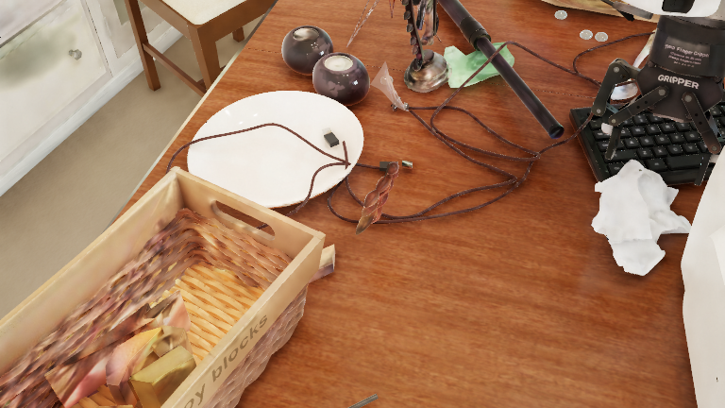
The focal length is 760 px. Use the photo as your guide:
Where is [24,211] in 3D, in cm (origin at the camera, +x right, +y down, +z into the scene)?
(-91.7, 1.9, 205.2)

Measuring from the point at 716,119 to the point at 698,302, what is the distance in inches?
14.81

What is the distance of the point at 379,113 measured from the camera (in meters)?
1.032

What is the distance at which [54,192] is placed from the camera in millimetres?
2098

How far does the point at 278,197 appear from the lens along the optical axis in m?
0.917

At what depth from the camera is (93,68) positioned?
7.517 ft

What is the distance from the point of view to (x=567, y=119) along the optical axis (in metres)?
1.000

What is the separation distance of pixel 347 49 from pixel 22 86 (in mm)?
1298

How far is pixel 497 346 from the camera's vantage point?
2.499ft

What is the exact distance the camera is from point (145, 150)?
2199mm

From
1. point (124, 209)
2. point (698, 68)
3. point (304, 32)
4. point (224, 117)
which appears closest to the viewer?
point (698, 68)

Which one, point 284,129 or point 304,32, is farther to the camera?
point 304,32

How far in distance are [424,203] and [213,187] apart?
263 millimetres

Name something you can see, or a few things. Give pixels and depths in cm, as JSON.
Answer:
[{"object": "dark candle holder", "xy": [314, 45], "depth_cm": 106.3}, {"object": "black rod", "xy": [511, 76], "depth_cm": 99.5}, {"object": "dark metallic statuette", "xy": [426, 60], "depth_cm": 105.2}, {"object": "crumpled white paper", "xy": [638, 229], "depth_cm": 80.5}]

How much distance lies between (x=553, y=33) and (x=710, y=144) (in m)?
0.435

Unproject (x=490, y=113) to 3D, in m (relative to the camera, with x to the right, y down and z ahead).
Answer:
(0.172, -0.121, 1.017)

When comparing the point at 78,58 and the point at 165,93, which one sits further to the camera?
the point at 165,93

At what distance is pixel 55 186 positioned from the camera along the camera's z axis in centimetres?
211.4
